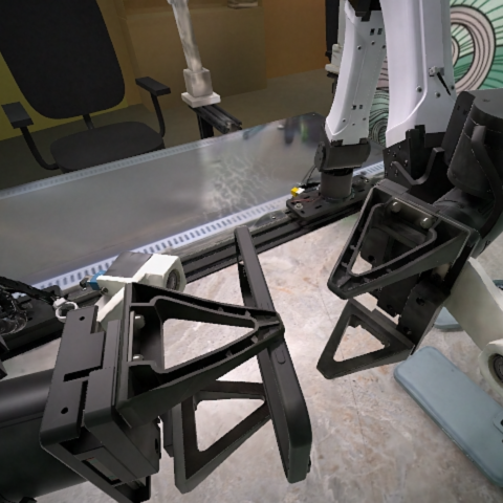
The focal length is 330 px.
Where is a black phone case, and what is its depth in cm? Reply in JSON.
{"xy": [292, 431], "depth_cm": 13.6}
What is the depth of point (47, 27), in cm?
147.9
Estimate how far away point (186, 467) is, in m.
0.19
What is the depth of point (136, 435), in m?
0.14
